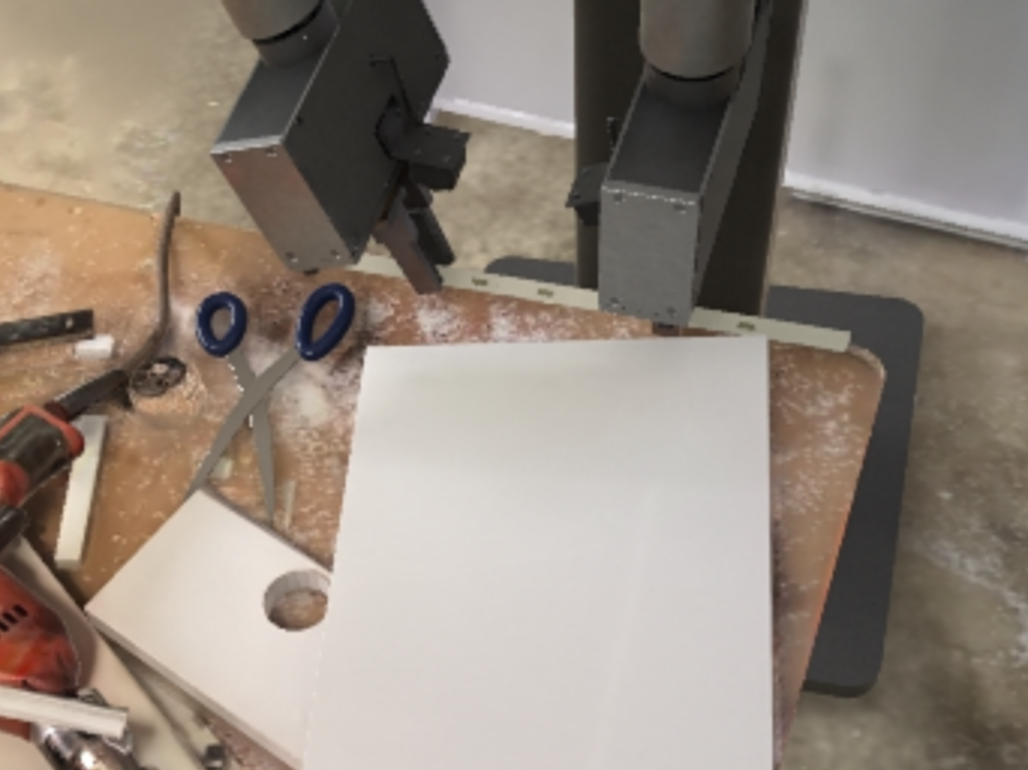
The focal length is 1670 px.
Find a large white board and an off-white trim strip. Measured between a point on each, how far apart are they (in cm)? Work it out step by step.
Large white board: at (596, 705), depth ≈ 71.8 cm
Off-white trim strip: at (795, 329), depth ≈ 87.4 cm
Offset across the image ≈ 22.9 cm
Depth offset = 87.4 − 71.8 = 15.6 cm
Total distance = √(offset across the image² + depth offset²) = √(22.9² + 15.6²) = 27.7 cm
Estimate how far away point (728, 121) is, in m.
0.743
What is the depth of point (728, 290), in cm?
140.5
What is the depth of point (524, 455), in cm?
79.3
